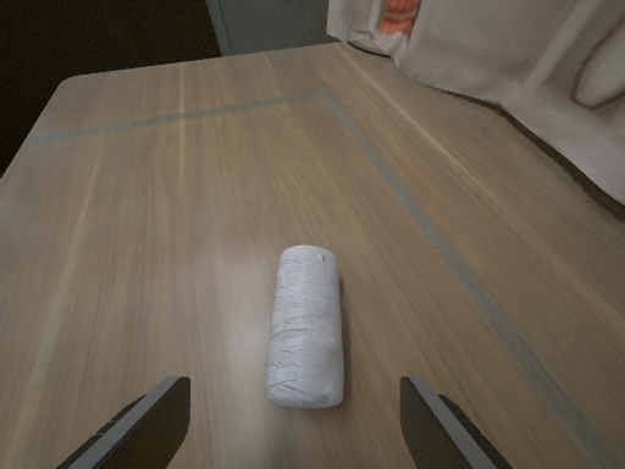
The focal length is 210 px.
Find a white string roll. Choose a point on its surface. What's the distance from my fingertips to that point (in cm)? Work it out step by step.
Where the fingertips would meet: at (295, 395), depth ≈ 8.1 cm
White string roll: at (310, 280), depth ≈ 14.6 cm
Ahead = object depth - fingertip depth = 14.6 - 8.1 = 6.5 cm
Right of the fingertips ≈ 0.5 cm
Down from the fingertips ≈ -3.0 cm
Distance = √(ahead² + right² + down²) = √(6.5² + 0.5² + (-3.0)²) = 7.2 cm
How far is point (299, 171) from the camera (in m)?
0.276
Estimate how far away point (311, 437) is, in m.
0.141
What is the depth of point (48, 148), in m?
0.303
